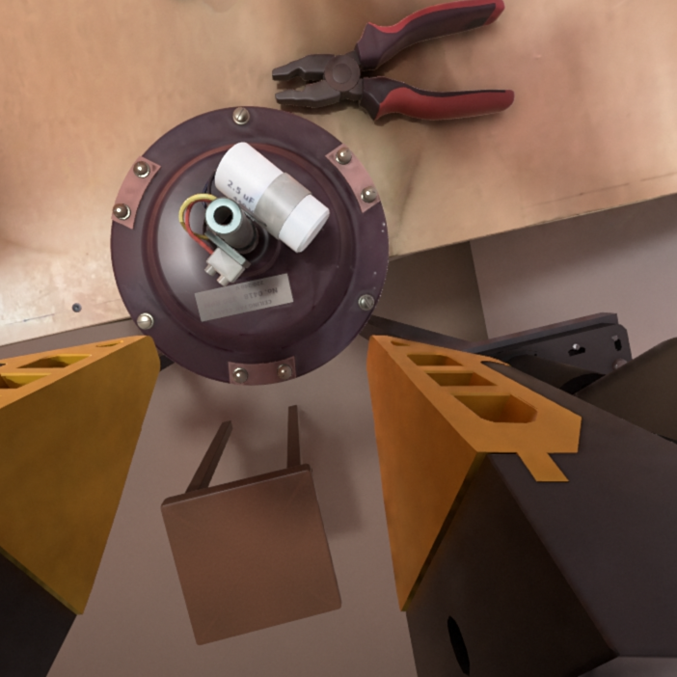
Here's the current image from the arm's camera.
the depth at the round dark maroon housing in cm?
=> Approx. 16.7 cm.
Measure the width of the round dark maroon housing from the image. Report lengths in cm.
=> Approx. 18.3 cm.
